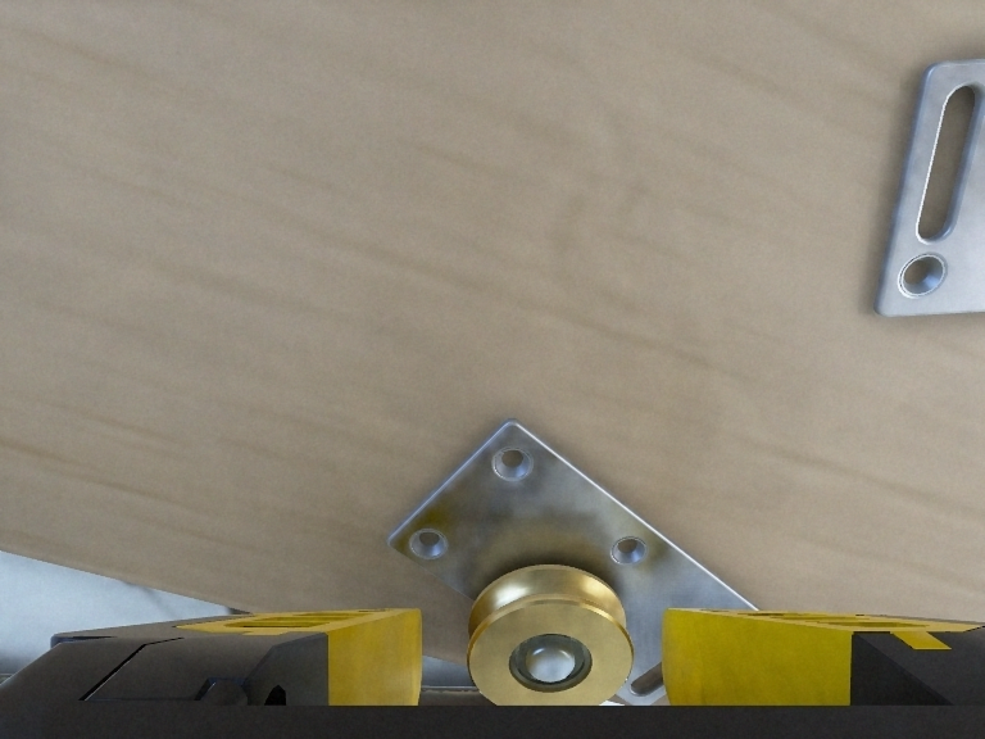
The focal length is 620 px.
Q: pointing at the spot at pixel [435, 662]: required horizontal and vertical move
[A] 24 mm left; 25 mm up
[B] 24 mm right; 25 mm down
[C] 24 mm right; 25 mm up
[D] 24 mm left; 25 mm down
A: D
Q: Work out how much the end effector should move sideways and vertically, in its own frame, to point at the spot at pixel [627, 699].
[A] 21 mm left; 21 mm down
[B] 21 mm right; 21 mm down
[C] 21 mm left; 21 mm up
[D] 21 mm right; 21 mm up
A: B
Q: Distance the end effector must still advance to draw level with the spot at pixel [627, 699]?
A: 18 mm.
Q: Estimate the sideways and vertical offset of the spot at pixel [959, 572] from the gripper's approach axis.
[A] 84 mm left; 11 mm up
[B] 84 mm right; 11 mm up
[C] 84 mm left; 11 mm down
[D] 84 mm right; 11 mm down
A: B
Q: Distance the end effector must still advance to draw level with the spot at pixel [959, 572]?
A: 7 mm.
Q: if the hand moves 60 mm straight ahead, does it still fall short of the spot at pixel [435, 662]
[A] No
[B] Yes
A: A
